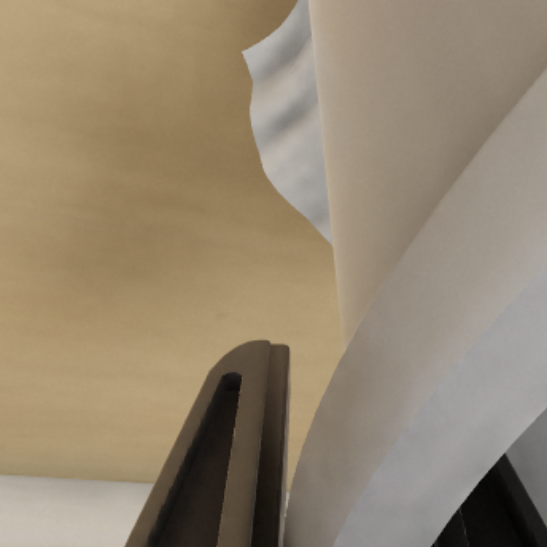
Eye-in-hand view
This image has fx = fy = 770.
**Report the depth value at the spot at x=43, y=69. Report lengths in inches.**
13.3

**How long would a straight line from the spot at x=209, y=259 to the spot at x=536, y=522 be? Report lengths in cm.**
36.9

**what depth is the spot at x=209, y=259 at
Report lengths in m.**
0.438

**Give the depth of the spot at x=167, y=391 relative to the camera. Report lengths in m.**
0.526

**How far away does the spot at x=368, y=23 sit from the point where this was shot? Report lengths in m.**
0.103

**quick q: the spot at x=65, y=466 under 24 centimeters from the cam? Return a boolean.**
false

